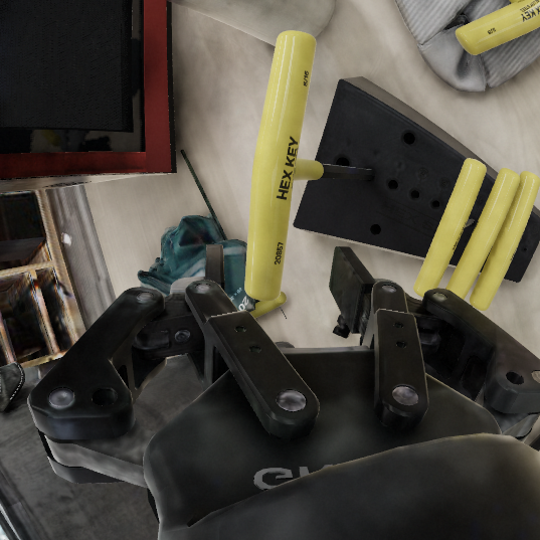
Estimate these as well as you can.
distance from camera to the spot at pixel (188, 19) = 39.5 cm
Euclidean distance the thinnest small hex key at pixel (500, 261) to the microwave at pixel (96, 55) = 37.8 cm
the thinnest small hex key at pixel (500, 261) distance to camera = 18.0 cm
the microwave at pixel (96, 55) distance from lens = 30.7 cm
the spot at pixel (5, 374) depth from viewpoint = 30.7 cm
